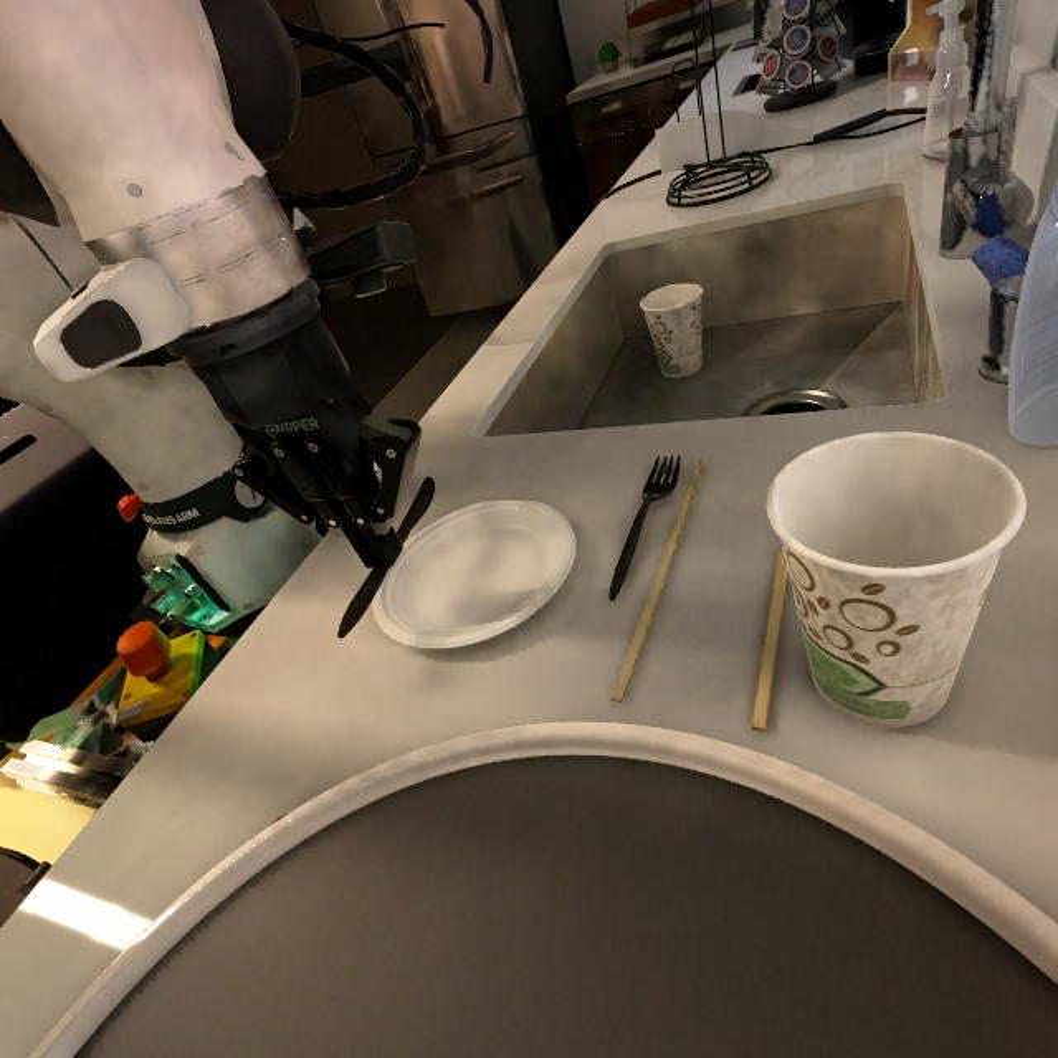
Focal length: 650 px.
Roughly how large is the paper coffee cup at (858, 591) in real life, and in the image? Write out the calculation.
Actual span ≈ 12.6 cm
Edge pixels: (817, 689), (926, 433)
Span in pixels = √((926 − 817)² + (689 − 433)²) = 278 px
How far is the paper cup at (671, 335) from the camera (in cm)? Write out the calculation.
Actual span ≈ 13.6 cm
Edge pixels: (671, 284), (671, 378)
Span in pixels = 378 − 284 = 94 px
Depth = focal length × actual span / span in pixels = 650 × 13.6 / 94 = 94.0 cm
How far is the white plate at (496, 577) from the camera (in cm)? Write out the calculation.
Actual span ≈ 15.0 cm
Edge pixels: (376, 622), (570, 526)
Span in pixels = √((570 − 376)² + (622 − 526)²) = 216 px
Depth = focal length × actual span / span in pixels = 650 × 15.0 / 216 = 45.1 cm
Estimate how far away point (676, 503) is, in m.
0.471
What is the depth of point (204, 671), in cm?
62.6
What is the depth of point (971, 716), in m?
0.292
